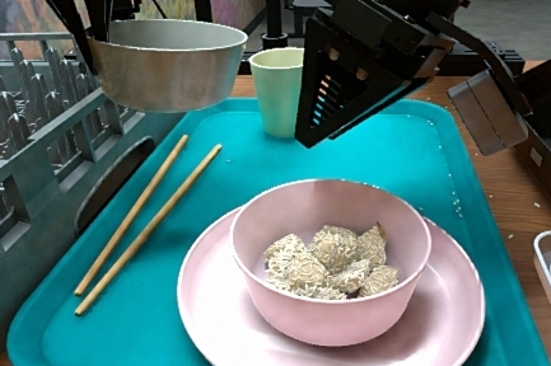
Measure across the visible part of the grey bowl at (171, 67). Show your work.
Physical size ≈ 9.9 cm
Edges: (95, 66), (238, 66)
Size in pixels = 238 − 95 = 143 px
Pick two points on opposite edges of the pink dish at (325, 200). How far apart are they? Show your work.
Physical size ≈ 11.1 cm
Edges: (236, 262), (427, 262)
Size in pixels = 427 − 236 = 191 px
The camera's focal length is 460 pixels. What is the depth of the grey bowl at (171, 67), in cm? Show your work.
Distance = focal length × physical size / size in pixels = 460 × 9.9 / 143 = 31.8 cm
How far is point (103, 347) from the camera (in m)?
0.281
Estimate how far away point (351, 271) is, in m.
0.294
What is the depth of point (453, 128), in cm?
48.0
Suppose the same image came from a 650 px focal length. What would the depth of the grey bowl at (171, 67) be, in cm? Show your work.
Distance = focal length × physical size / size in pixels = 650 × 9.9 / 143 = 45.0 cm
